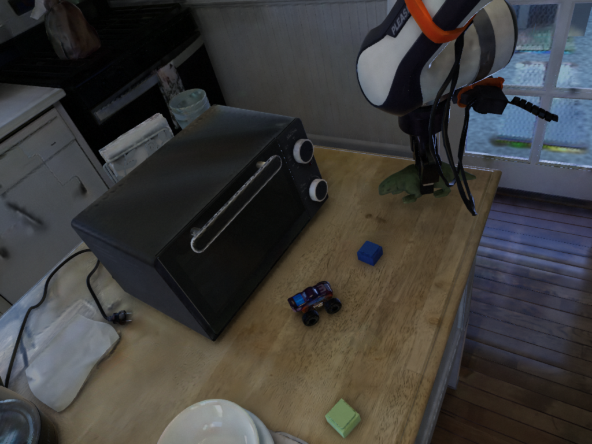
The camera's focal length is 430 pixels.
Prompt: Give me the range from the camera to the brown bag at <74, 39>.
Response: The depth is 173.0 cm.

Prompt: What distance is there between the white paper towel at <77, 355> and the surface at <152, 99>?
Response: approx 154.6 cm

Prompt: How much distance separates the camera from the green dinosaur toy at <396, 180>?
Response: 72.8 cm from the camera.

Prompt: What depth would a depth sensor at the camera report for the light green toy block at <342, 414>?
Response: About 54.3 cm.

